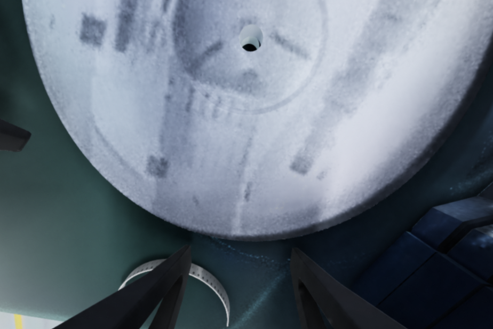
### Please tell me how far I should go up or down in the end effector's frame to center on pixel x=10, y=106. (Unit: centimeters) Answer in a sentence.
The gripper's vertical error to pixel x=10, y=106, expressed in its own frame, is 8.4cm up.

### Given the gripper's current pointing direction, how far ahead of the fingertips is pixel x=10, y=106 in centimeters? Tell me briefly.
The axial distance from the jaws to pixel x=10, y=106 is 1.6cm.

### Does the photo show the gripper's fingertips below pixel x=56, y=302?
No.

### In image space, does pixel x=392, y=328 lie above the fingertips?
No.

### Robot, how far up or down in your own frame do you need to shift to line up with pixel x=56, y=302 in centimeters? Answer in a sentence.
Looking through the wrist camera, the vertical separation between the gripper's forward line and pixel x=56, y=302 is 6.1cm down.

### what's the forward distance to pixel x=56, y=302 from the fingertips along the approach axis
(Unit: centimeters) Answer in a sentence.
In the pointing direction, the distance still to close between the jaws and pixel x=56, y=302 is 1.0cm.

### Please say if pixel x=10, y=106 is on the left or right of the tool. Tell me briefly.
Pixel x=10, y=106 lies to the gripper's left.

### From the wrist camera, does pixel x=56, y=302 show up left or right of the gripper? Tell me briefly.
Pixel x=56, y=302 is positioned to the gripper's left.

